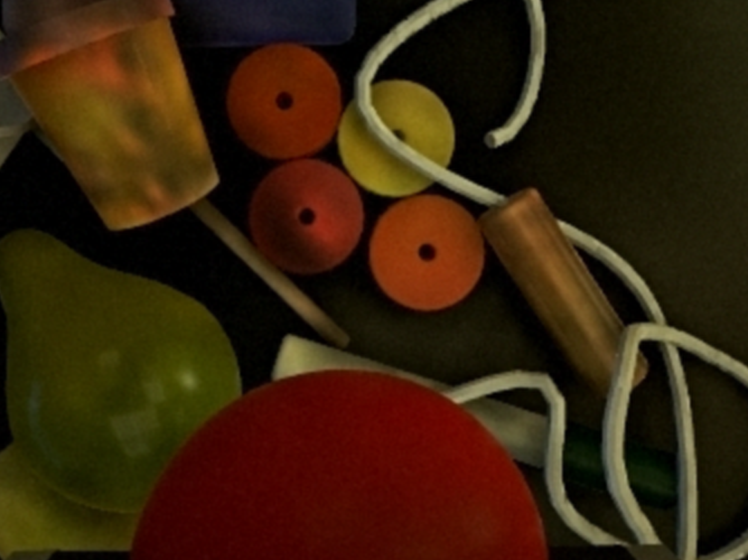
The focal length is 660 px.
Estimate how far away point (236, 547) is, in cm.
6.1
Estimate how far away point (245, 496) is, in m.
0.063
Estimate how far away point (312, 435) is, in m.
0.066
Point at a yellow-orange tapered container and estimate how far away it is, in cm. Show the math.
Pixel: (115, 61)
Edge pixels: (70, 11), (154, 220)
Size in pixels = √((154 - 70)² + (220 - 11)²) = 225 px
Physical size ≈ 5.5 cm
Distance = focal length × physical size / size in pixels = 660 × 5.5 / 225 = 16.1 cm
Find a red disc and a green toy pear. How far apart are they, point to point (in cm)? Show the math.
Red disc: at (276, 196), depth ≈ 20.3 cm
Green toy pear: at (70, 321), depth ≈ 16.5 cm
Offset across the image ≈ 5.8 cm
Depth offset = 20.3 - 16.5 = 3.8 cm
Total distance = √(offset across the image² + depth offset²) = √(5.8² + 3.8²) = 6.9 cm
